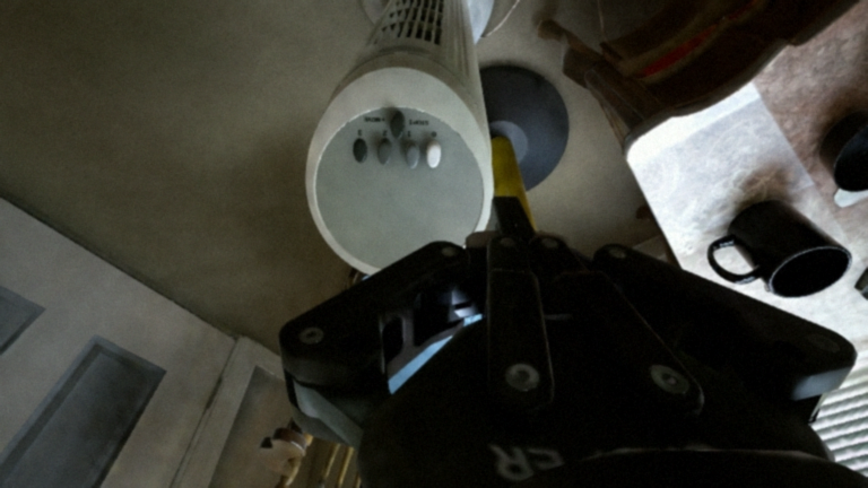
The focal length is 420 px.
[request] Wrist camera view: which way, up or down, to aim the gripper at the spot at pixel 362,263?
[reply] Down
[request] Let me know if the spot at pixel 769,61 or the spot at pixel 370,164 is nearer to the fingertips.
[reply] The spot at pixel 370,164
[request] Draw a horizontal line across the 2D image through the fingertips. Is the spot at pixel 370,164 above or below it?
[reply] Above
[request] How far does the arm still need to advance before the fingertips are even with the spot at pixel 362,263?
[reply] About 14.6cm
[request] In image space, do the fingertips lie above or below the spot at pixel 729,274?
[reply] Above
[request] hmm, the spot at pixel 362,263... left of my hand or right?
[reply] Left
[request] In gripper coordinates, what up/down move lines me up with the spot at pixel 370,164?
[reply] Down by 2.6cm
